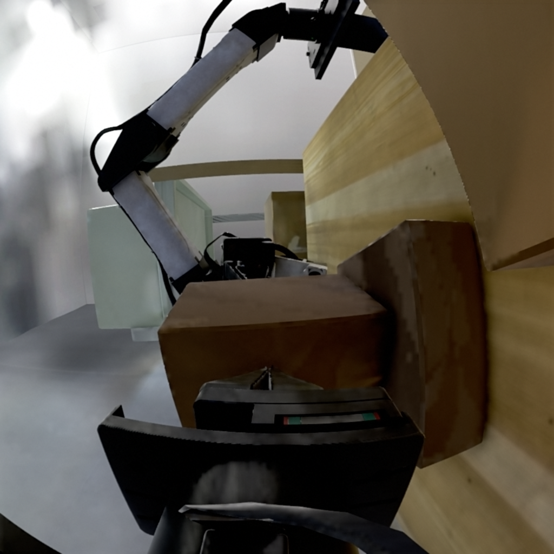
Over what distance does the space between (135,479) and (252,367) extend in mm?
117

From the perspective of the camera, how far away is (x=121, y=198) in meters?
0.380

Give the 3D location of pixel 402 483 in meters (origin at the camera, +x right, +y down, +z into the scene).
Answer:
(0.041, 0.067, 0.069)

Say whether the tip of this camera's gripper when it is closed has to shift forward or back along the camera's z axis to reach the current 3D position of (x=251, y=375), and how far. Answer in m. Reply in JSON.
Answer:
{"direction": "back", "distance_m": 0.039}

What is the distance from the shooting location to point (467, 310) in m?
0.158

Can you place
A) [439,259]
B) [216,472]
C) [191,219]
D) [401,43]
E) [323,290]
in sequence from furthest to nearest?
[191,219] → [323,290] → [439,259] → [401,43] → [216,472]

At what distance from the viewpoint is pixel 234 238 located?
358mm

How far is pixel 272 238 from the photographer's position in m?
0.817

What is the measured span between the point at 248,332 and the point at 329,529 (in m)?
0.155

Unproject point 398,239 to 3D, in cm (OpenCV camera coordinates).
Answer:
(8.0, -2.4, 17.2)

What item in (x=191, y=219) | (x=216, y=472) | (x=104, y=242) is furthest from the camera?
(x=191, y=219)

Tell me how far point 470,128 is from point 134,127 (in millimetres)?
413

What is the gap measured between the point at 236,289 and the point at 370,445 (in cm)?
19.5

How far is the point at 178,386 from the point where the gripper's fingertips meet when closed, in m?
0.066

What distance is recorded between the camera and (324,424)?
74 millimetres

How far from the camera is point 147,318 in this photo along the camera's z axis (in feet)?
2.403

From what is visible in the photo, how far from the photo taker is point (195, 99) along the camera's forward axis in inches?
13.95

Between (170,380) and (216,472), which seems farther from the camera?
(170,380)

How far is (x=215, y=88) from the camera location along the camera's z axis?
36.3cm

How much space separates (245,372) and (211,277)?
10.22 inches

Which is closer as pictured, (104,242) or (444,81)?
(444,81)

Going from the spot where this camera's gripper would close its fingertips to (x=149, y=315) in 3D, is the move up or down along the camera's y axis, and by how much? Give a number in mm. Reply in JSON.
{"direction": "down", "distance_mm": 44}

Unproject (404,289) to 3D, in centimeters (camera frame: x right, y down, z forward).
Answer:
(8.2, 0.8, 16.9)

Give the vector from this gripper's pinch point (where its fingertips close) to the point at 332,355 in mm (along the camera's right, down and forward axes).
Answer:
(43, -9, 17)

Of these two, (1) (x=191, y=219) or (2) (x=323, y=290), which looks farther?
(1) (x=191, y=219)

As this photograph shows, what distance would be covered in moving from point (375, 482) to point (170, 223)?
16.58 inches

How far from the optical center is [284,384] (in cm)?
10.3
